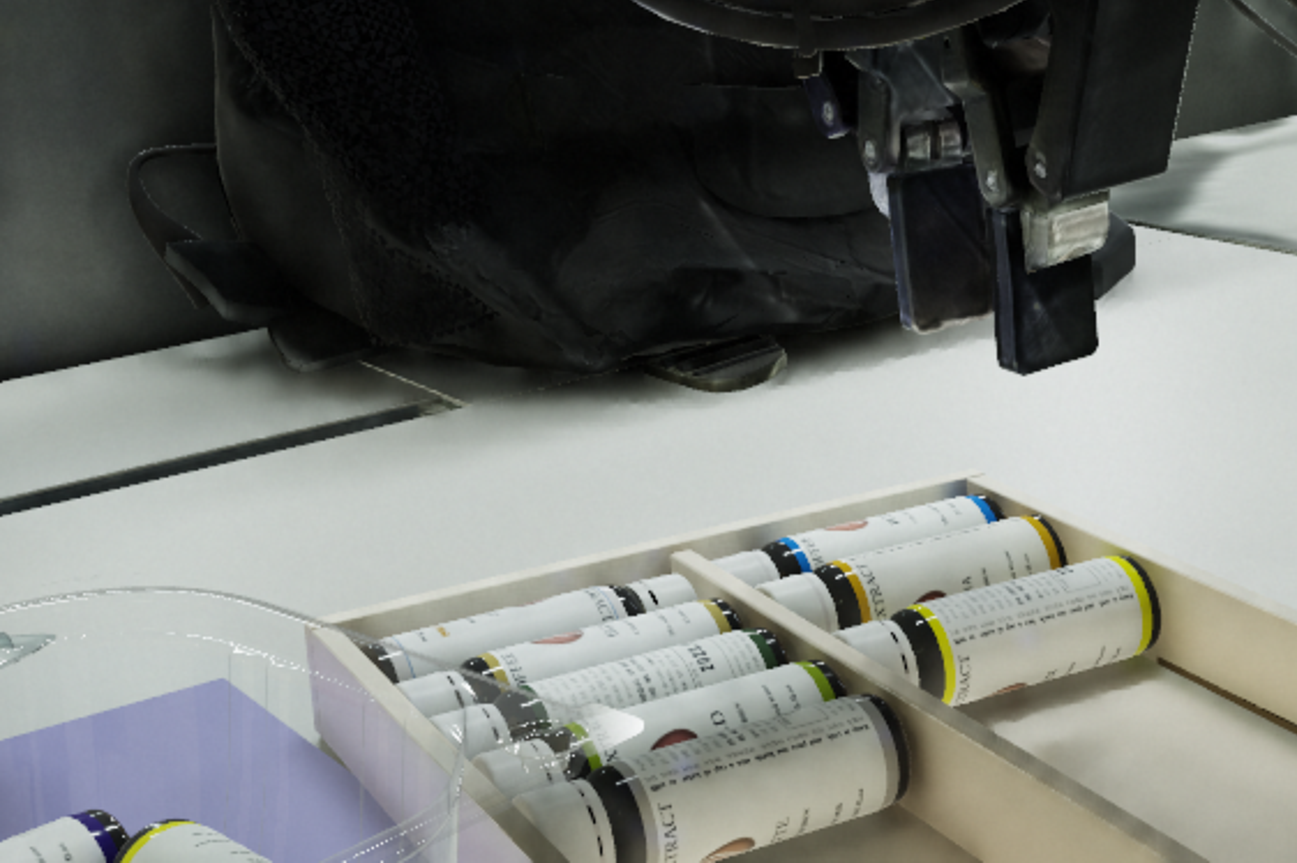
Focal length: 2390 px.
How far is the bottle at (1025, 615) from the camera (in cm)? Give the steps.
Physical size ≈ 2.3 cm
Endpoints: (1016, 579), (1041, 680)
Size in the image = √((1041 - 1016)² + (680 - 579)²) = 104 px
Distance from the camera = focal length · physical size / size in the image = 2390 · 2.3 / 104 = 52.9 cm
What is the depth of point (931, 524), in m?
0.59
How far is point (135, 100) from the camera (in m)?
0.92
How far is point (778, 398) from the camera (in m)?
0.80
